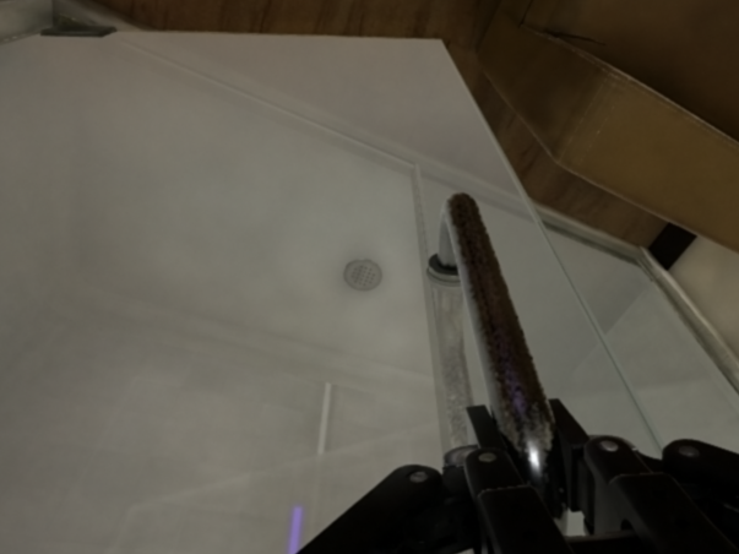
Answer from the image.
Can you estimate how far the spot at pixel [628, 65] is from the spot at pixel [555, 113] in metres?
Looks like 0.235 m.

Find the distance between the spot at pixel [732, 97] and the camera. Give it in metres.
About 0.685 m from the camera.

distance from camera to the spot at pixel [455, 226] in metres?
Approximately 0.236 m.

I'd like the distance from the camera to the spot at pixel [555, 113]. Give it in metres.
About 0.549 m from the camera.

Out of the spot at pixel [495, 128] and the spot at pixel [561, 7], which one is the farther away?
The spot at pixel [495, 128] sits farther back.

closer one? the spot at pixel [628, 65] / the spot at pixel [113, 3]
The spot at pixel [628, 65] is closest.

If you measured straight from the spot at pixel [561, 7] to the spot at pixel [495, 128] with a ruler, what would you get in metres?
Best guess: 0.554 m.

